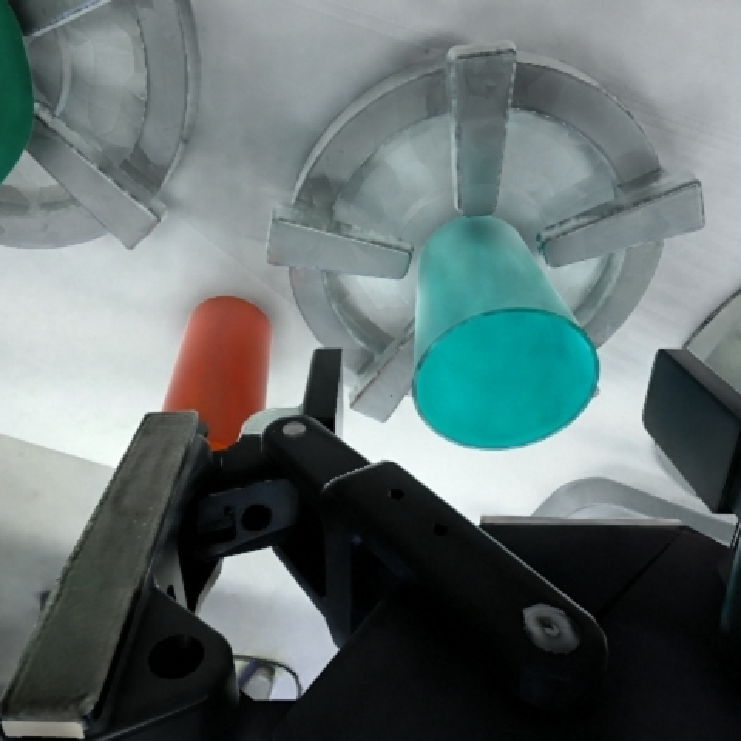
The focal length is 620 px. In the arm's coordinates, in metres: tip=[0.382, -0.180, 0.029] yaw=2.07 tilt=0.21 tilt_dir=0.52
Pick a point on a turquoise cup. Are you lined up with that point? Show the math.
Turquoise cup: at (502, 328)
Spot straight below the gripper: (458, 255)
Error right in the picture ≈ 0.015 m
Error up in the picture ≈ -0.020 m
Picture right, in the arm's axes = (cos(yaw), sin(yaw)) = (cos(2.07), sin(2.07)) = (-0.479, 0.878)
Picture up, in the arm's axes = (-sin(yaw), cos(yaw)) = (-0.878, -0.479)
Move = error right × picture right + error up × picture up = 0.015 × (-0.479, 0.878) + (-0.020) × (-0.878, -0.479) = (0.010, 0.023) m
New position = tip + move = (0.382, -0.180) + (0.010, 0.023) = (0.392, -0.157) m
Length of the move = √(0.010² + 0.023²) = 0.025 m
Lined up (within 0.02 m)? 0.025 ≥ 0.02, so no
